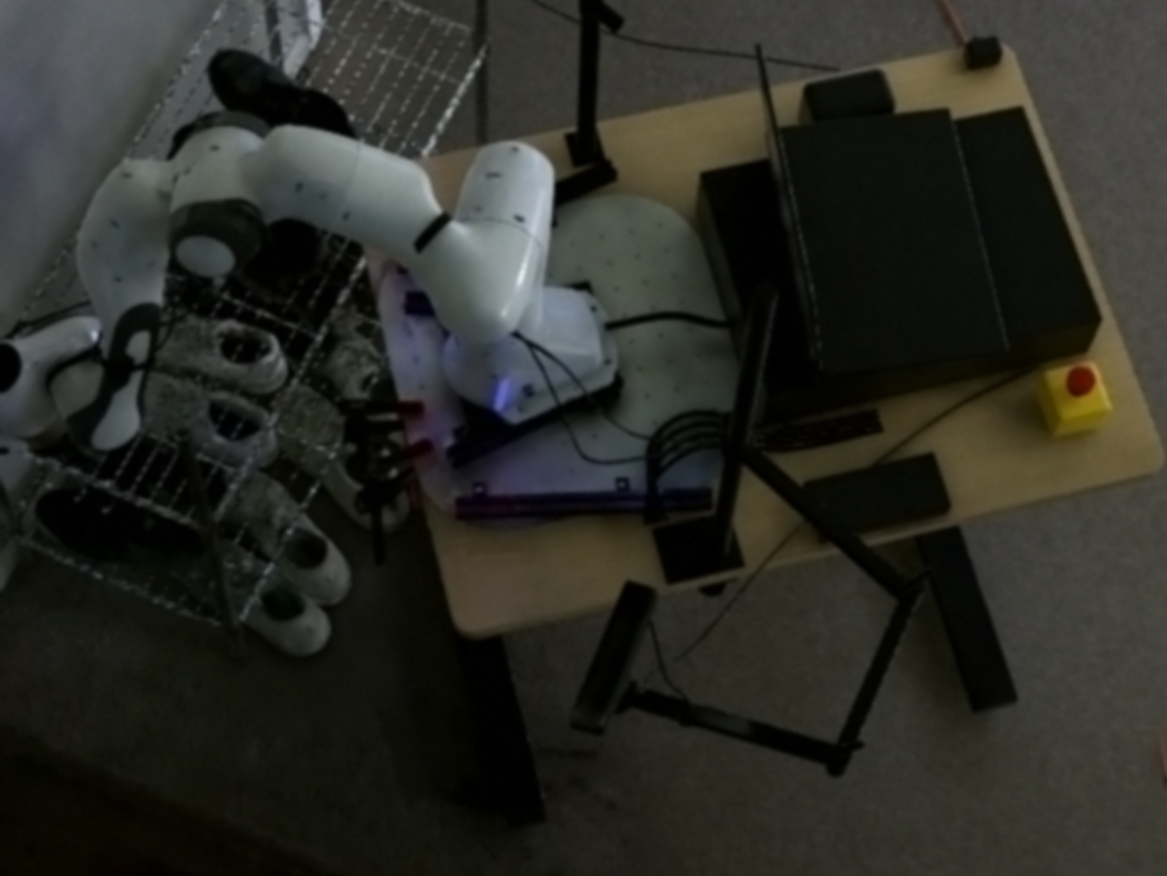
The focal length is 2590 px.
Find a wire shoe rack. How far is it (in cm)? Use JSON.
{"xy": [198, 504], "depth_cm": 357.3}
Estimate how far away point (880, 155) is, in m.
3.445
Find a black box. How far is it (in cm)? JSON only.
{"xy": [865, 205], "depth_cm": 340.9}
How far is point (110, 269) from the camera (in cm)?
308.5
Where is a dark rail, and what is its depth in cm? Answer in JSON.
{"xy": [556, 500], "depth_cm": 331.2}
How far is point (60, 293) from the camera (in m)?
3.973
